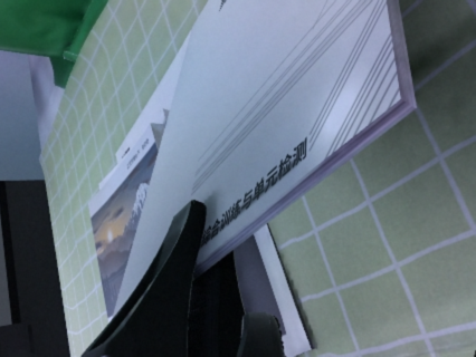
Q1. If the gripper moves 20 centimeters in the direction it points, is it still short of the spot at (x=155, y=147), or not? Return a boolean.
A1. True

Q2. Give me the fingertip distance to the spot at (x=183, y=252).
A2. It's 8.1 centimeters.

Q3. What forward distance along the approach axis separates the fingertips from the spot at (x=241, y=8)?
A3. It's 20.7 centimeters.

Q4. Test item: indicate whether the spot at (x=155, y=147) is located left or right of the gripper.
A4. Left, that's it.

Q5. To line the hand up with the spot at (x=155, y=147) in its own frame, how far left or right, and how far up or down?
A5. Move the gripper 7.9 centimeters left and 3.0 centimeters down.

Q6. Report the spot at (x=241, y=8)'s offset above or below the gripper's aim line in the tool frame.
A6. It's 8.3 centimeters up.

